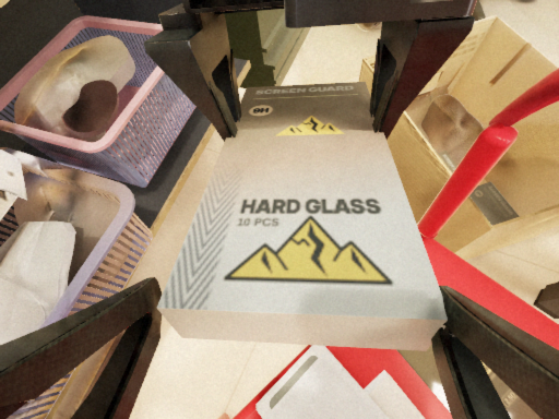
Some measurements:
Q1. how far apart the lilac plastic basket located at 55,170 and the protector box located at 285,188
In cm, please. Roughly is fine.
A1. 45

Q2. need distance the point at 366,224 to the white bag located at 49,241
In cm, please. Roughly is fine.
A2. 39

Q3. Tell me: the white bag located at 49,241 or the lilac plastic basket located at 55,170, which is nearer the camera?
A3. white bag

